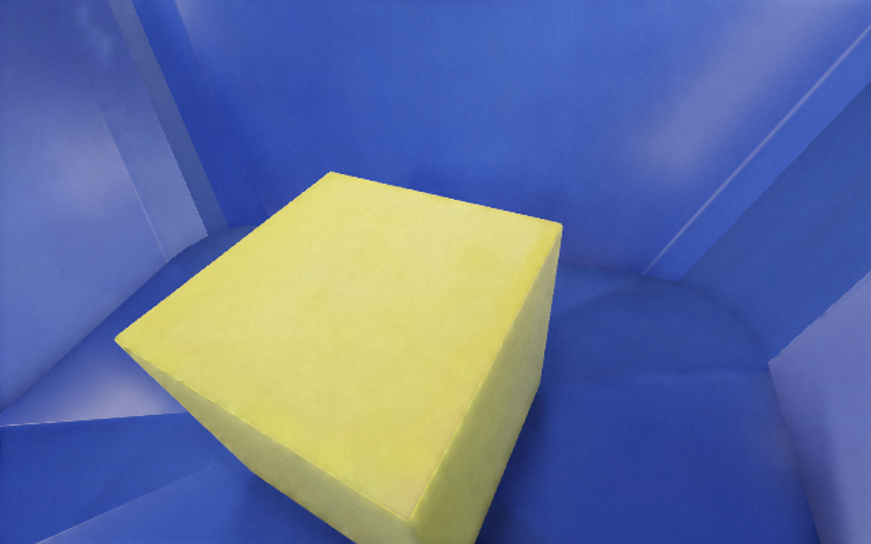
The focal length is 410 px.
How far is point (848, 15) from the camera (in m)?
0.12
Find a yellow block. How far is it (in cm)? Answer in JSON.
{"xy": [398, 351], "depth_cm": 6.1}
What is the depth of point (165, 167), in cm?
18.7
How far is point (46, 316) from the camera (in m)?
0.14
